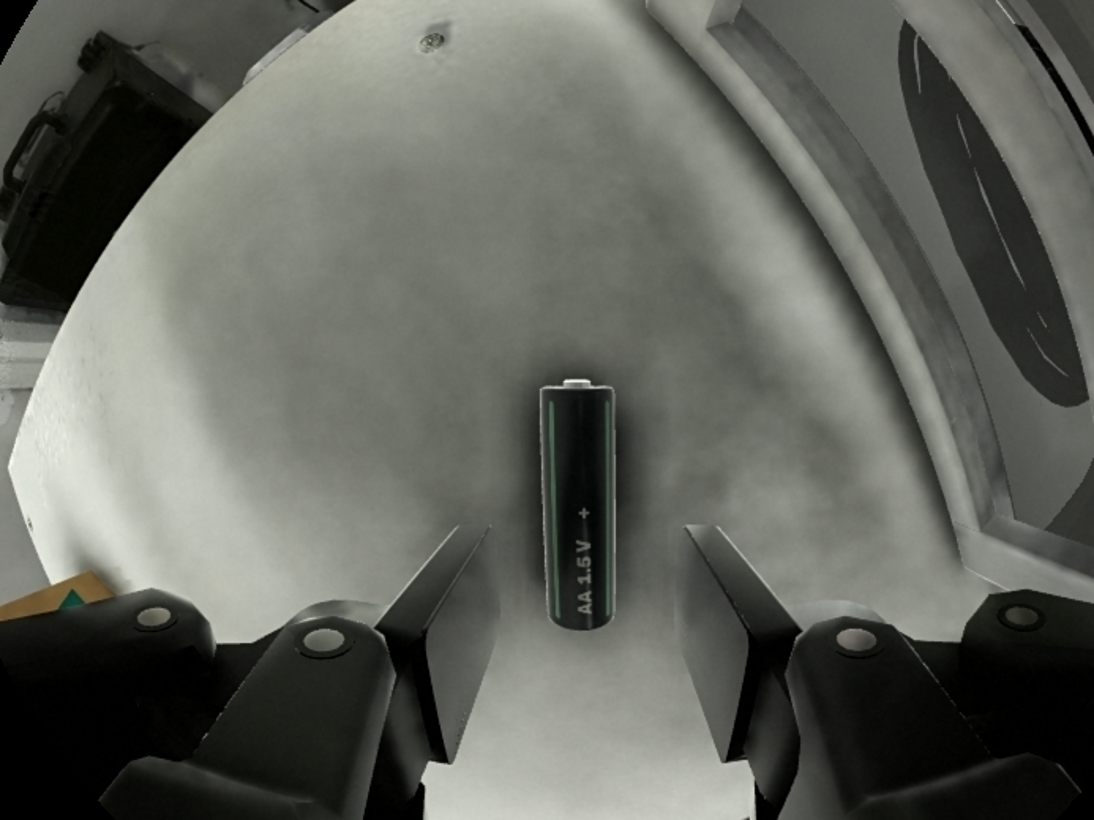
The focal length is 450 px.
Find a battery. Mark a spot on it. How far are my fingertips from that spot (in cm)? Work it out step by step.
Where the fingertips would meet: pixel (587, 578), depth ≈ 7.5 cm
Battery: pixel (580, 577), depth ≈ 7.9 cm
Ahead = object depth - fingertip depth = 7.9 - 7.5 = 0.4 cm
Right of the fingertips ≈ -0.1 cm
Down from the fingertips ≈ 0.2 cm
Straight-line distance = sqrt(ahead^2 + right^2 + down^2) = sqrt(0.4^2 + (-0.1)^2 + 0.2^2) = 0.5 cm
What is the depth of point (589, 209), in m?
0.094
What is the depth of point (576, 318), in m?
0.094
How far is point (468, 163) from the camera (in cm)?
9.4
